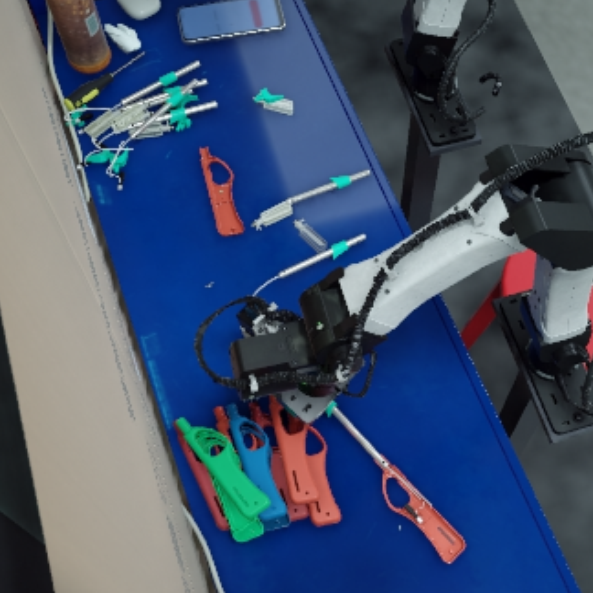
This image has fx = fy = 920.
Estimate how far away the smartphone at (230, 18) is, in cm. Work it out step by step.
Actual span ≈ 15.6 cm
Edge pixels: (179, 26), (281, 12)
Apparent span = sqrt((281 - 179)^2 + (26 - 12)^2) = 103 px
Depth = focal length * actual span / apparent span = 920 * 15.6 / 103 = 139.3 cm
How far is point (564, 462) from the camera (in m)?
1.930
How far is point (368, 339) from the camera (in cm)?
88.2
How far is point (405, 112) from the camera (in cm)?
228.5
